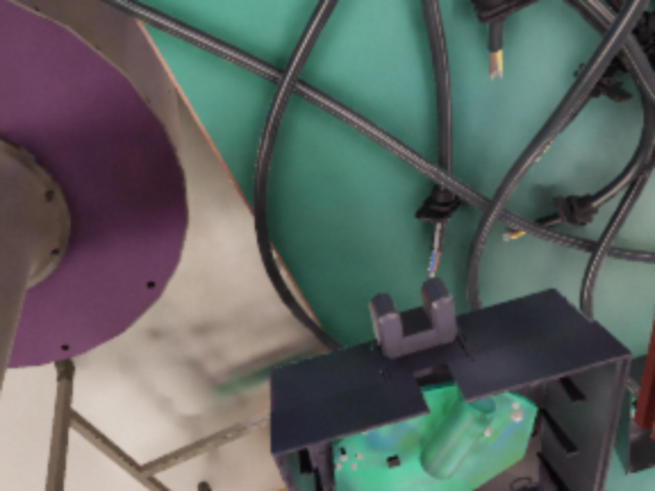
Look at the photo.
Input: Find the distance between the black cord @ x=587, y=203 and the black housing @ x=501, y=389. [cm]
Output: 19.2 cm.
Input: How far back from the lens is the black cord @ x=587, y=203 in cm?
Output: 30.3 cm.
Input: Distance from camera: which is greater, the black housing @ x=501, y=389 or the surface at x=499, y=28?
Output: The surface at x=499, y=28.
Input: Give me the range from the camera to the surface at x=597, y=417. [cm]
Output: 15.3 cm.
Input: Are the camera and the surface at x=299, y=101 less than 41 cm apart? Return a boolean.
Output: True
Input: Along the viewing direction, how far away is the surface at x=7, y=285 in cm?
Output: 65.7 cm.
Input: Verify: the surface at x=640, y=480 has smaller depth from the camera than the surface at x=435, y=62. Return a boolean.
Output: False
